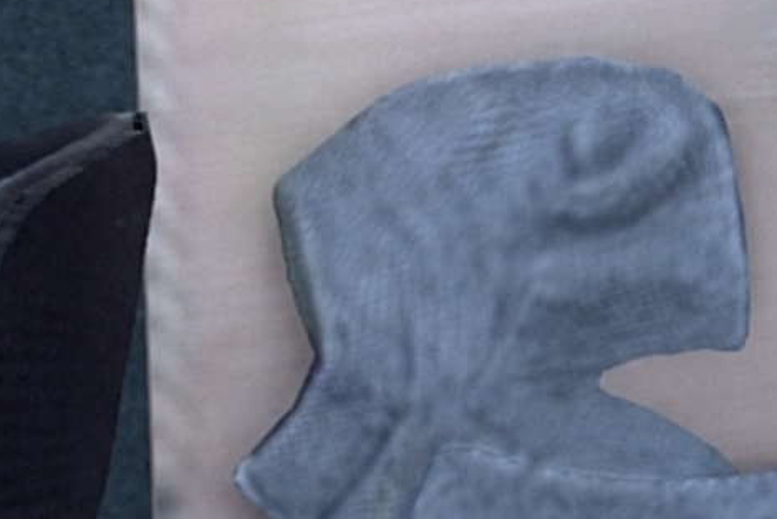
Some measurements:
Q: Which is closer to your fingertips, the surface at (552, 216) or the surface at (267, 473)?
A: closer: the surface at (552, 216)
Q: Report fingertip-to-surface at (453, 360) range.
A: Around 7.2 centimetres, I'd say.
